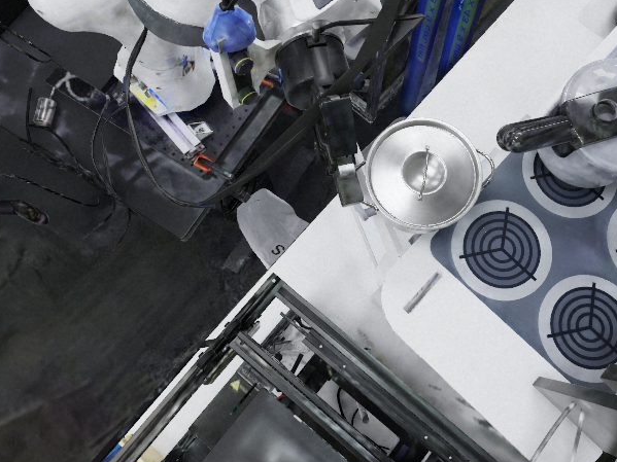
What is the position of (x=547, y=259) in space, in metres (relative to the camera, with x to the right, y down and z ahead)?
(0.276, 0.033, 0.502)

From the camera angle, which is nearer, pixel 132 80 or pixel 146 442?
pixel 146 442

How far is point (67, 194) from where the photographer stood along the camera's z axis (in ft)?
6.731

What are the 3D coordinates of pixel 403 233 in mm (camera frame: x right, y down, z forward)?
(223, 4, 1046)

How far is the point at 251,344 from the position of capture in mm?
515

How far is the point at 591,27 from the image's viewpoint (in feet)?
3.711

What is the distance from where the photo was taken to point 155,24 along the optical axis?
1.656 feet

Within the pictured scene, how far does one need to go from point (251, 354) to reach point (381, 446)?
0.580 metres

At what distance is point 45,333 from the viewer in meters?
1.933

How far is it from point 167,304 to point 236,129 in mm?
1079

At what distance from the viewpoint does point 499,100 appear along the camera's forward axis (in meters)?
1.102

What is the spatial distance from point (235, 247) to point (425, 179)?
1495 mm

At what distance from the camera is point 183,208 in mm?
1059

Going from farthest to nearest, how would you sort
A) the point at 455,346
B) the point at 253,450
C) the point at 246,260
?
the point at 246,260, the point at 253,450, the point at 455,346

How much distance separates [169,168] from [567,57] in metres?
1.032

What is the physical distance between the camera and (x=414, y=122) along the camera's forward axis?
468mm

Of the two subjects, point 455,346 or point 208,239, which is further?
point 208,239

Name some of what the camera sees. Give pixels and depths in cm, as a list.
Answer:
- silver cookware (415, 194): 45.1 cm
